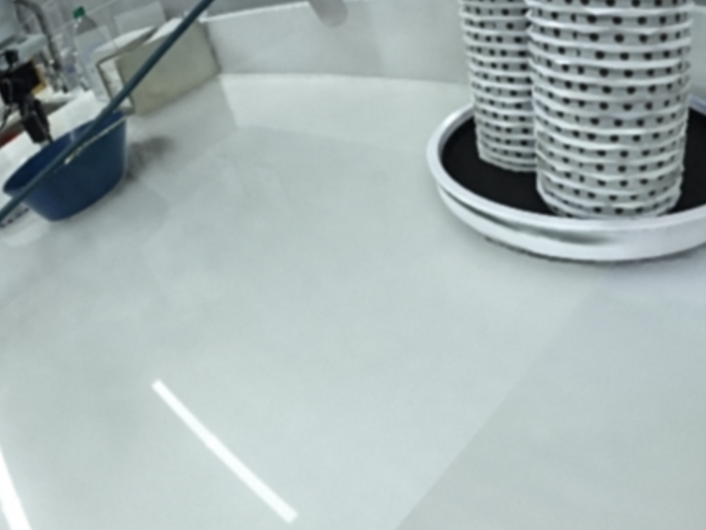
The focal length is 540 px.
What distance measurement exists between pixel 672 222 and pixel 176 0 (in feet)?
3.14

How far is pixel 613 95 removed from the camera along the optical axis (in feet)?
0.75

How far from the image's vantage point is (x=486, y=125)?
1.151 ft

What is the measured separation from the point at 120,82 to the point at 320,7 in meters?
0.48

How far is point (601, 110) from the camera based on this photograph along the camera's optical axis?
0.769 feet

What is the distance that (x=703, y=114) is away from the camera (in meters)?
0.34

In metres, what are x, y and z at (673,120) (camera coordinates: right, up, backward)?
(0.160, 0.080, -0.235)

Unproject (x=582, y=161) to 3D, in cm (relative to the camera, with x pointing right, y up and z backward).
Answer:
(11.4, 5.5, -25.3)

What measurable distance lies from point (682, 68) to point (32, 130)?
0.91 meters

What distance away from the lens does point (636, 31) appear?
0.20 m

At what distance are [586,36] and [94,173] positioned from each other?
513 mm

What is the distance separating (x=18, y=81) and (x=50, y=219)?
1.203 feet

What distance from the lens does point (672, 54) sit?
213mm

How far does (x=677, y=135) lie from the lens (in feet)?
0.78

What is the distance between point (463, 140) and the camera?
0.40 m

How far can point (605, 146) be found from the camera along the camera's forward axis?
24.2 cm

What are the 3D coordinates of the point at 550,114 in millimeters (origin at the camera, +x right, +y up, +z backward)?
(100, 82, -261)
